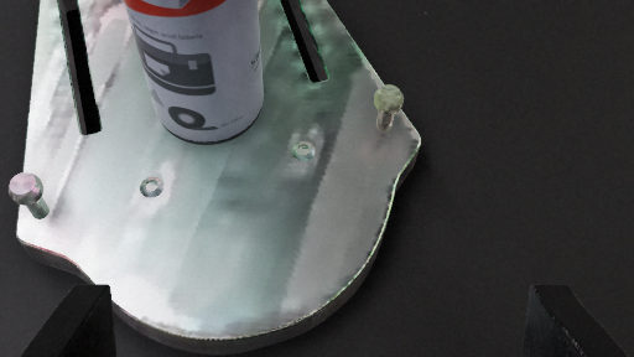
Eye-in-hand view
Need the left-right offset of the flat plate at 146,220 wrt the fingertips. (Unit: cm) Answer: Should be 7.5 centimeters to the left.
Say how far the tool tip is from point 549,174. (Unit: cm) Answer: Distance is 22.5 centimeters.
Are the gripper fingertips closer than 10 centimeters to point 499,104? Answer: No
Vertical offset of point 581,60 w.r.t. gripper axis, end-effector frame. (Unit: cm) Answer: Around 2.4 centimeters up, I think.
What's the approach-axis offset to the flat plate from the fingertips? (Unit: cm) Answer: 14.8 centimeters in the pointing direction.
Point 581,60, left or right of the fingertips, and how much? (Unit: cm) Answer: 14.2 centimeters to the right, roughly.
